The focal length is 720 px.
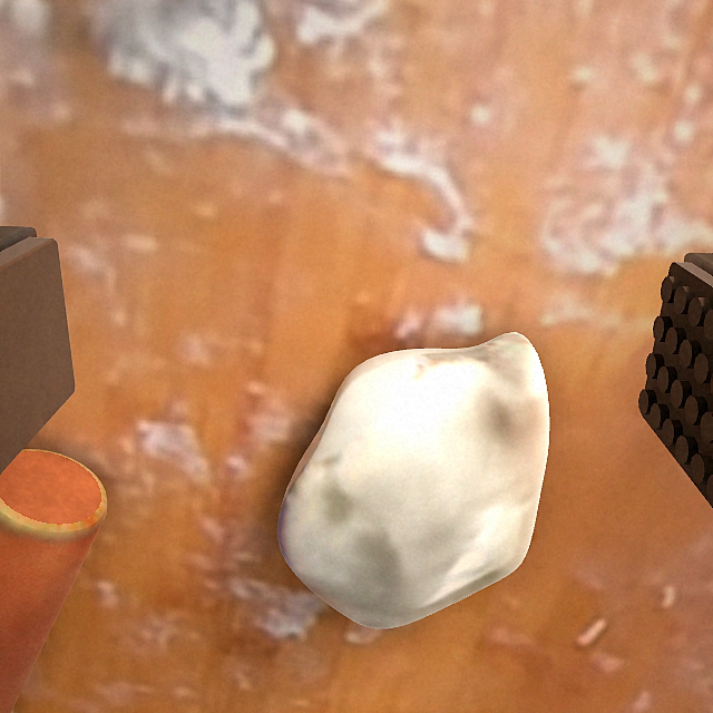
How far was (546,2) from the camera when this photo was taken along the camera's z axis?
5.72 inches

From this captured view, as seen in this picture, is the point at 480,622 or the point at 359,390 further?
the point at 480,622

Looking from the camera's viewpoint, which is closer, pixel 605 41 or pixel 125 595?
pixel 605 41

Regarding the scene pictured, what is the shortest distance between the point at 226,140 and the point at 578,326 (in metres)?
0.091

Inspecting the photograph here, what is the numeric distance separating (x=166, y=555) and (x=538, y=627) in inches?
4.21

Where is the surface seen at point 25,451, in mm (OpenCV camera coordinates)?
(-81, 23, 177)

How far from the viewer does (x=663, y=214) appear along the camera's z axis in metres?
0.161

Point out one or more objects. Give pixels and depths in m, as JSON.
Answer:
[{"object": "dough ball", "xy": [449, 494], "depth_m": 0.154}]

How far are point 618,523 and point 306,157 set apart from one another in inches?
4.87

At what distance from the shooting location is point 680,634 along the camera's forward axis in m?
0.206

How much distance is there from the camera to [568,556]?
196mm

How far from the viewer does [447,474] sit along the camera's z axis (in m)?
0.154

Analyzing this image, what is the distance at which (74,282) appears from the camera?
170 millimetres

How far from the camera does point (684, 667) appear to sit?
0.210 metres

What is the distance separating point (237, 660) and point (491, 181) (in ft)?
0.503

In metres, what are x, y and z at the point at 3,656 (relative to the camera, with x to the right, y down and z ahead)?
(-0.086, 0.073, 0.175)

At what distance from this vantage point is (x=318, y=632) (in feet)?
0.683
